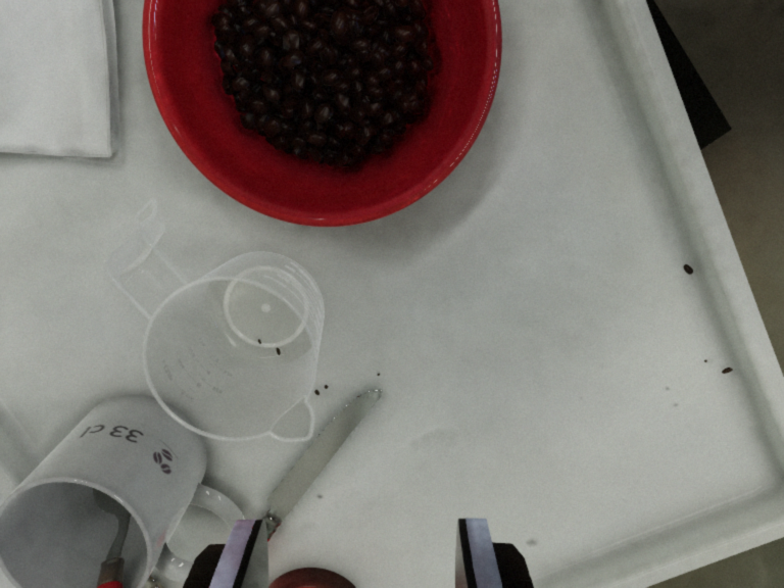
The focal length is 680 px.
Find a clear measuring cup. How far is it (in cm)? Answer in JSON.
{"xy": [223, 348], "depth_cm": 39.9}
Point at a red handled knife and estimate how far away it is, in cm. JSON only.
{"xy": [300, 472], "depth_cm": 42.3}
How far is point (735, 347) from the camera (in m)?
0.39
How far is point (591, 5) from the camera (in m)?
0.35
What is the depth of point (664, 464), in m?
0.42
